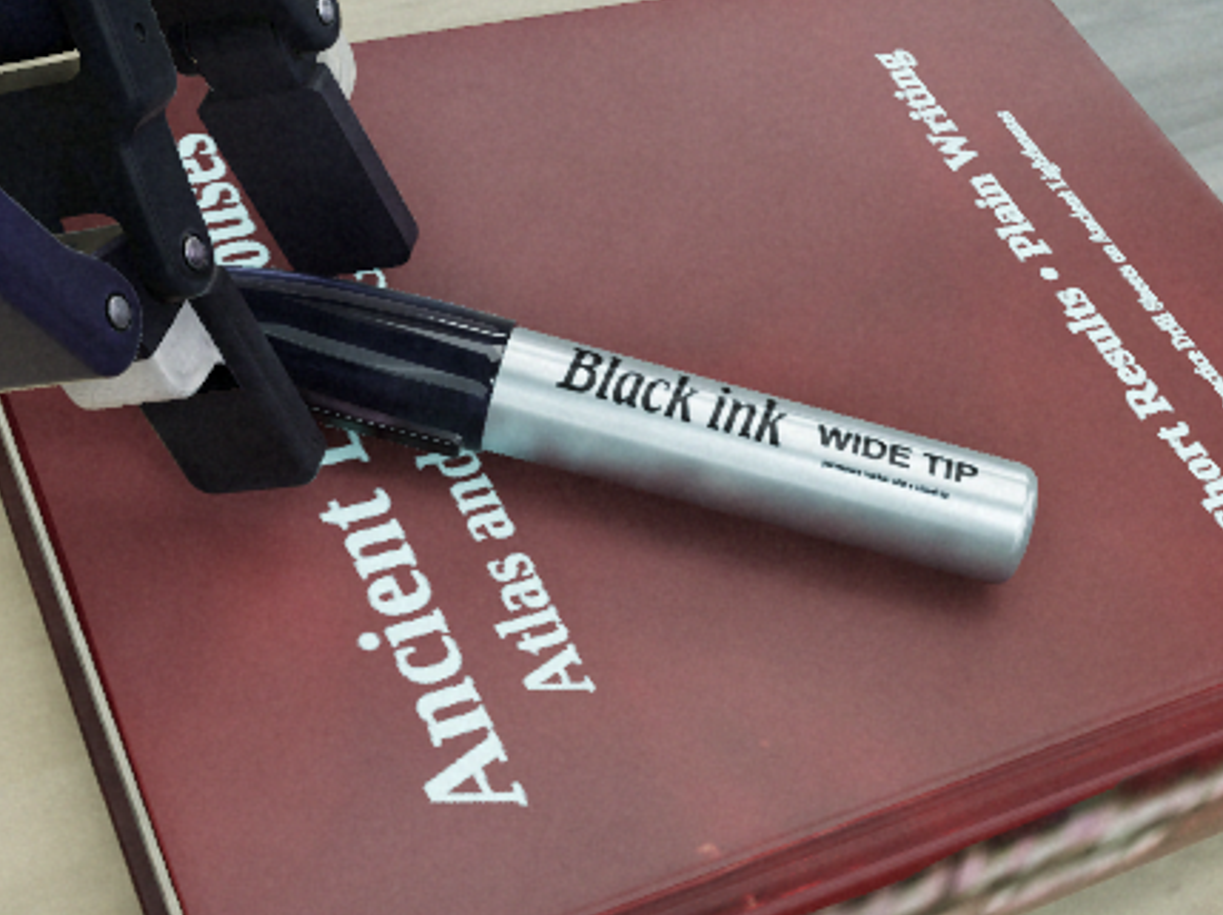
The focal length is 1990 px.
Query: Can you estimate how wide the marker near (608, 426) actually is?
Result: Approximately 0.8 inches.
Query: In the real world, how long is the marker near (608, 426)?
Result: Approximately 3.5 inches.
